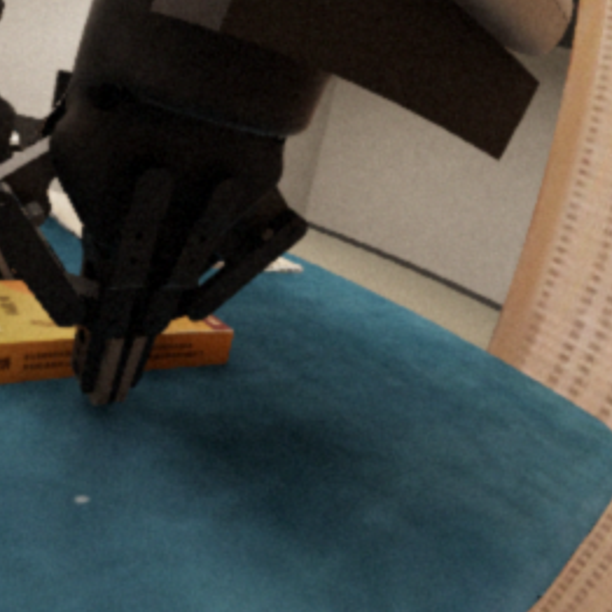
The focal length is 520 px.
| straight-line distance the surface at (x=108, y=283) to the surface at (x=216, y=356) | 4.7 inches. |
| the surface at (x=29, y=174) depth value | 5.1 inches. |
| closest between the surface at (x=370, y=71) and the surface at (x=108, y=283) | The surface at (x=370, y=71). |
| true distance the surface at (x=370, y=71) to the surface at (x=29, y=174) | 3.9 inches. |
| proximity winner the surface at (x=167, y=8) vs the surface at (x=134, y=230) | The surface at (x=167, y=8). |
| measured depth of the surface at (x=216, y=356) | 10.8 inches. |
| viewer distance to the surface at (x=68, y=150) | 5.1 inches. |
